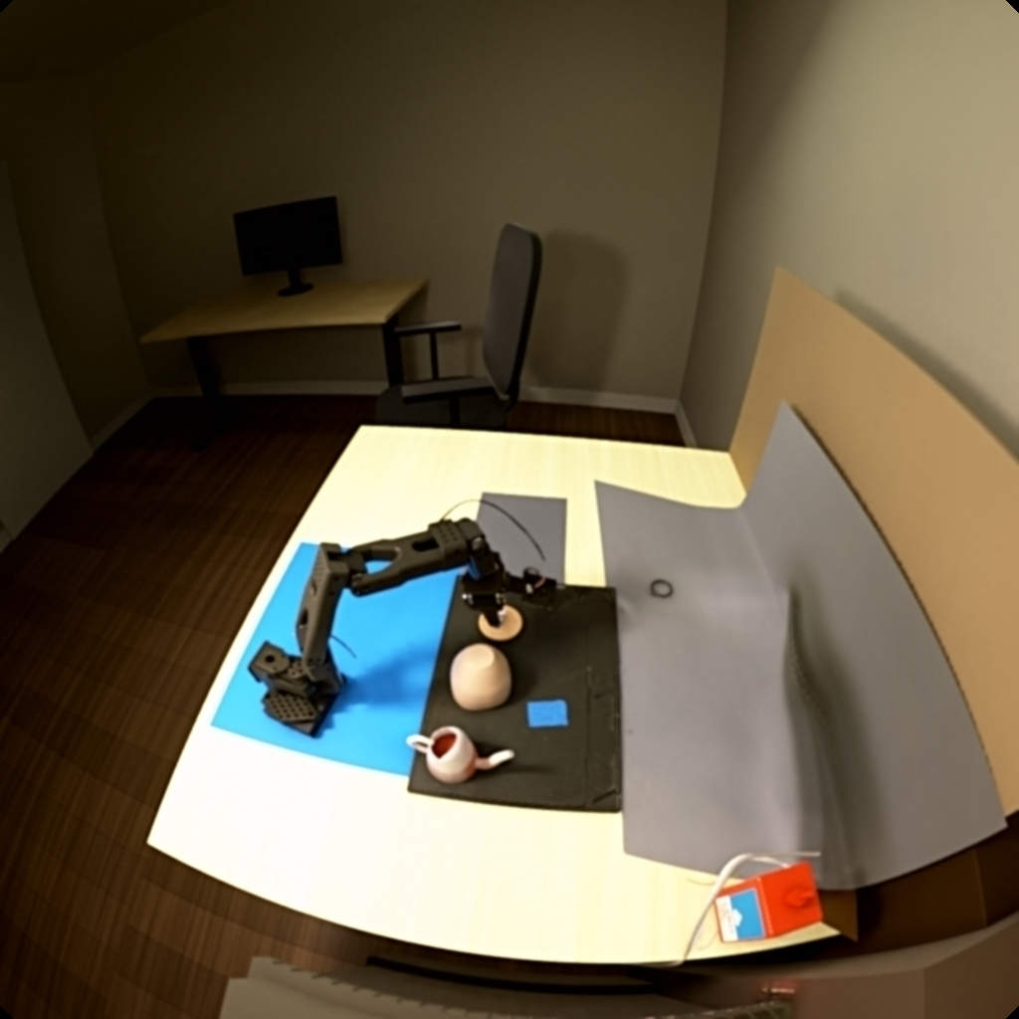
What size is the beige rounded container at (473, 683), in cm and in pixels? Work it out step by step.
True span ≈ 7.6 cm
Edge pixels: (451, 676), (510, 676)
Span in pixels = 510 − 451 = 59 px
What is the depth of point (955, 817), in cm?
25.5
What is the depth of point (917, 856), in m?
0.28
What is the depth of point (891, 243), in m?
0.72
